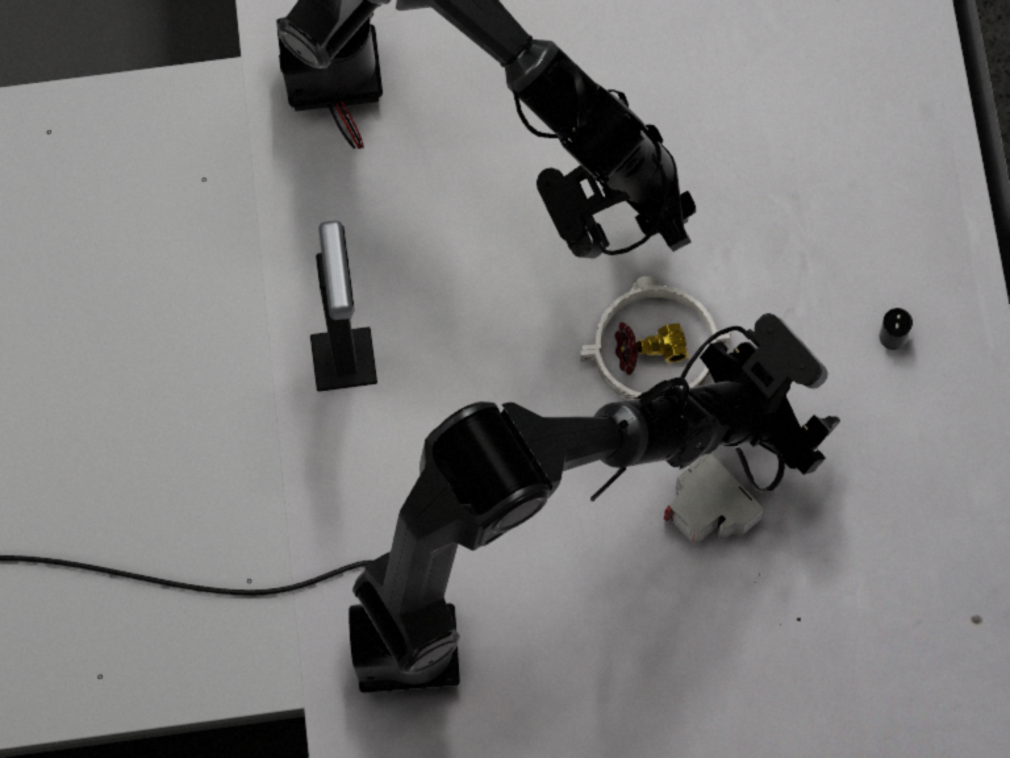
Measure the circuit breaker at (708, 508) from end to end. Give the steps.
Actual size ≈ 7.8 cm
Endpoints: (678, 476), (733, 534)
Size in the image = √((733 − 678)² + (534 − 476)²) = 80 px
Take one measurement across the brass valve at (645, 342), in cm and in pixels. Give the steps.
Actual size ≈ 6.9 cm
Endpoints: (615, 351), (683, 333)
Size in the image = √((683 − 615)² + (351 − 333)²) = 70 px
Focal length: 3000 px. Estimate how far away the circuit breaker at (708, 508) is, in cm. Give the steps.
Distance from the camera = focal length × actual size ÷ size in the image = 3000 × 7.8 ÷ 80 = 292.5 cm
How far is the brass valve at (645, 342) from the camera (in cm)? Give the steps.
Distance from the camera = focal length × actual size ÷ size in the image = 3000 × 6.9 ÷ 70 = 295.7 cm
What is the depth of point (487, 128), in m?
3.032
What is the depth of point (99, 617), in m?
2.863
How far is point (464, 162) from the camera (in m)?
3.020
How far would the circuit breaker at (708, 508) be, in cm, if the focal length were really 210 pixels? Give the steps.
Distance from the camera = focal length × actual size ÷ size in the image = 210 × 7.8 ÷ 80 = 20.5 cm
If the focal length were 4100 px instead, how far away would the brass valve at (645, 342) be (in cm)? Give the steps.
Distance from the camera = focal length × actual size ÷ size in the image = 4100 × 6.9 ÷ 70 = 404.1 cm
